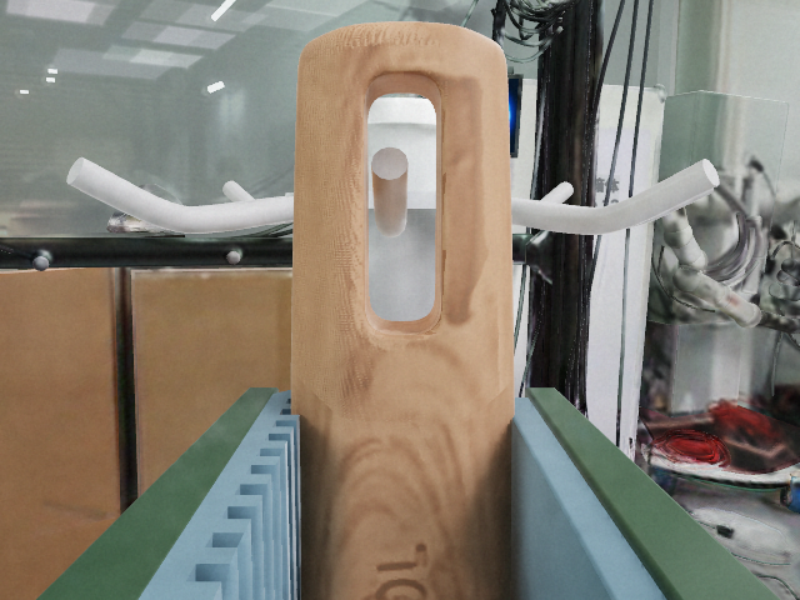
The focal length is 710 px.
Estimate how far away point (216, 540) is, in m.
0.045
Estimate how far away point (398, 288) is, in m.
0.121
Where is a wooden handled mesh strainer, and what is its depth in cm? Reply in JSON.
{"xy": [386, 385], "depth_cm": 6.7}
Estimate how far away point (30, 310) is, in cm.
155.9
